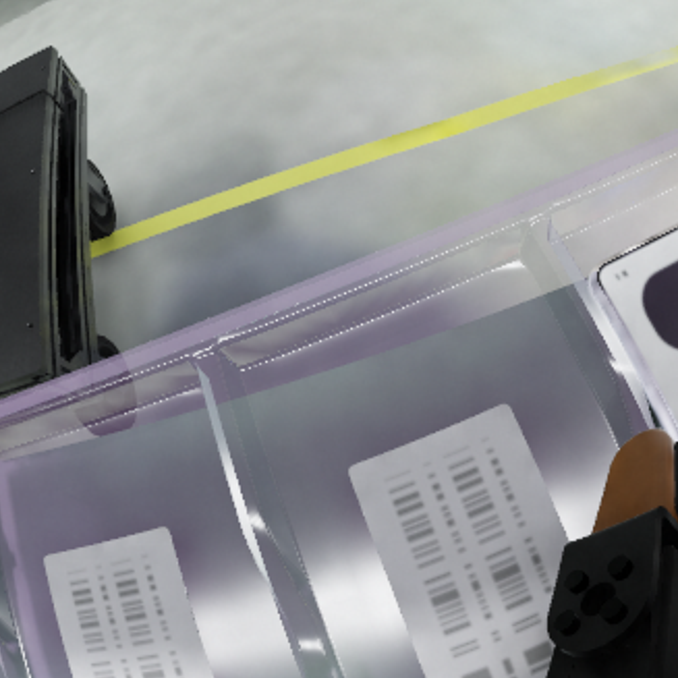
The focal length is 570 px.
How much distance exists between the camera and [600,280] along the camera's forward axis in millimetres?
139

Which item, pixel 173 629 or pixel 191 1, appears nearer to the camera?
pixel 173 629

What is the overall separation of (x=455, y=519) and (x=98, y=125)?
1.405 m

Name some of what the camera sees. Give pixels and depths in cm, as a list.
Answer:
- white label (465, 531): 13.4 cm

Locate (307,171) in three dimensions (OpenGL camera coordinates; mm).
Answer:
(-62, 333, -1086)

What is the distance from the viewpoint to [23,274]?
2.017 ft

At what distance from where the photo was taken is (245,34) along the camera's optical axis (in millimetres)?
1274

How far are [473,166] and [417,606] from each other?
1.008 meters

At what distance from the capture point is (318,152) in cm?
110.0

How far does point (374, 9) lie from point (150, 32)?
64.1 centimetres

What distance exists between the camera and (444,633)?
126 mm

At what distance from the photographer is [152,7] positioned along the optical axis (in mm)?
1403

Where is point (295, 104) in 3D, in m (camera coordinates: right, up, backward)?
(-0.095, 0.510, -1.156)

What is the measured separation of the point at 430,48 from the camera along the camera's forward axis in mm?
1151

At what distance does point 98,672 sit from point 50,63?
3.030ft

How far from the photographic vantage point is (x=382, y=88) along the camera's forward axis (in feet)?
3.712

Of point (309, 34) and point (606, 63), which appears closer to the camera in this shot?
point (606, 63)

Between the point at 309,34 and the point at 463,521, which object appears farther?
the point at 309,34
